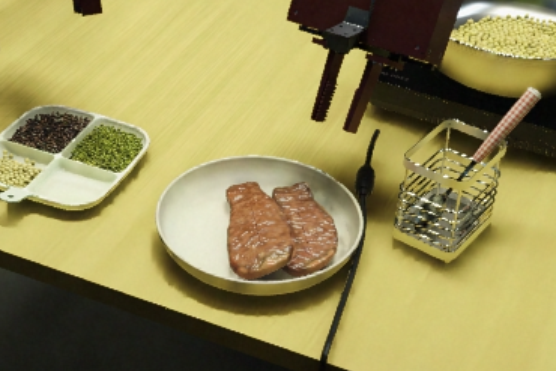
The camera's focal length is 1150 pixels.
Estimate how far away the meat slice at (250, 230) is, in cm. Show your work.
Real size ≈ 6.6 cm
Edges: (227, 231), (291, 229)
Size in the image = √((291 − 227)² + (231 − 229)²) = 64 px
Distance = focal length × real size ÷ size in the image = 1150 × 6.6 ÷ 64 = 118.6 cm
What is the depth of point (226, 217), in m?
1.216
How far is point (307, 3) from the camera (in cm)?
117.7
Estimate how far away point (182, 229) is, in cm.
119.9
